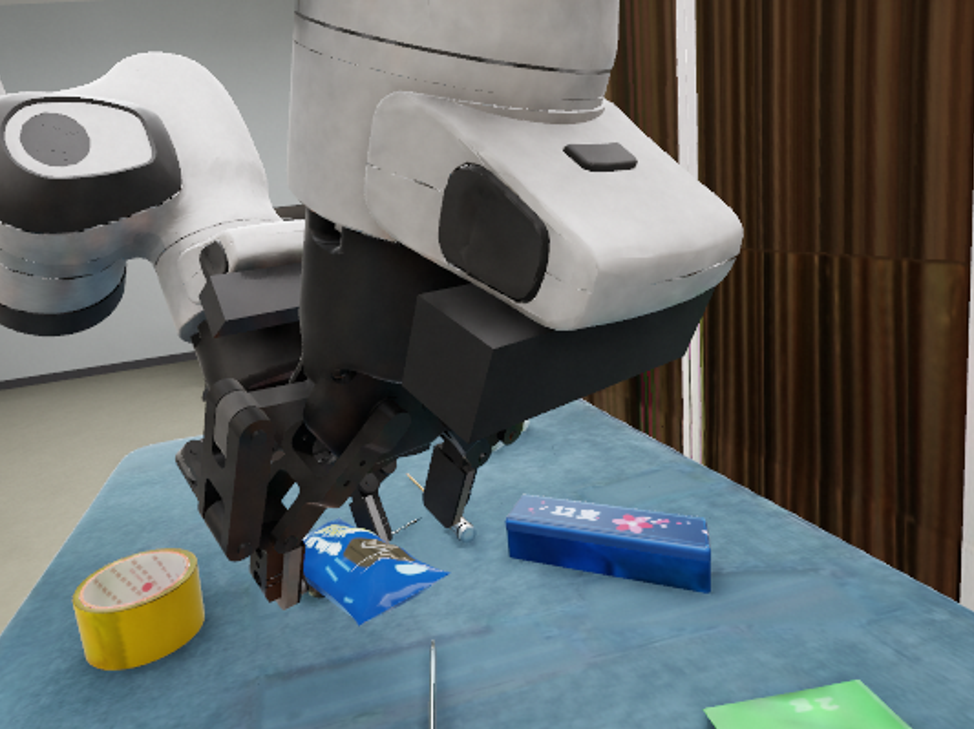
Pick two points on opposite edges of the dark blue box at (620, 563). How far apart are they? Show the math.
Physical size ≈ 16.0 cm
Opposite edges: (508, 546), (710, 578)
Size in pixels = √((710 - 508)² + (578 - 546)²) = 205 px
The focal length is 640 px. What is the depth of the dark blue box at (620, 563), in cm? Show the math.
Depth = focal length × physical size / size in pixels = 640 × 16.0 / 205 = 50.0 cm
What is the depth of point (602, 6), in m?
0.15
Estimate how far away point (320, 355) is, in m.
0.20
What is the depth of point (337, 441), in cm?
22.0
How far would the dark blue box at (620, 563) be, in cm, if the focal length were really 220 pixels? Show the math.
Depth = focal length × physical size / size in pixels = 220 × 16.0 / 205 = 17.2 cm
